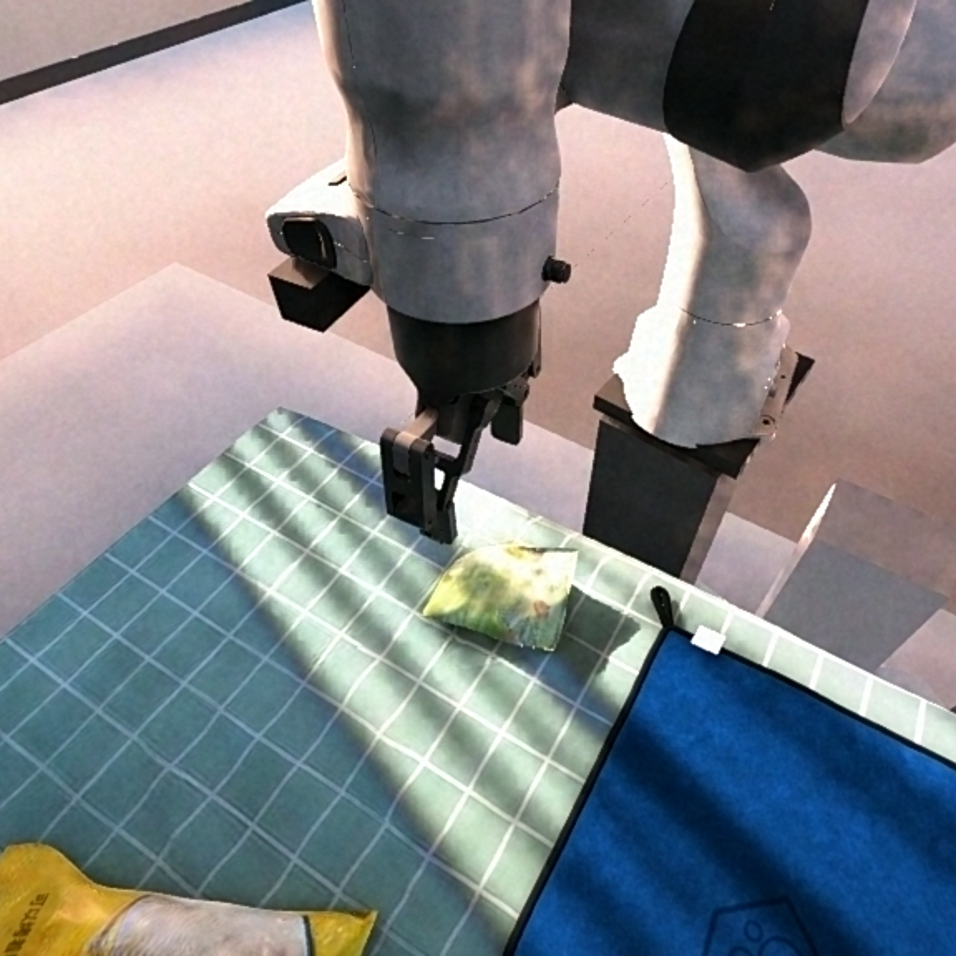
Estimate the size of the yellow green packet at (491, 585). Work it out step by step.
Real size ≈ 10.8 cm
Edge pixels: (443, 576), (567, 601)
Apparent size = √((567 - 443)² + (601 - 576)²) = 126 px
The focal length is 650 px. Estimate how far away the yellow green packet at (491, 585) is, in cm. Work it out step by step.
Distance = focal length × real size / apparent size = 650 × 10.8 / 126 = 55.7 cm
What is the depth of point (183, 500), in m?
0.625
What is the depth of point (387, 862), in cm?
43.2
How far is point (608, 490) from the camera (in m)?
0.776
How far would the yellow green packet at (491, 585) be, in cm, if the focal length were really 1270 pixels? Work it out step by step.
Distance = focal length × real size / apparent size = 1270 × 10.8 / 126 = 108.9 cm
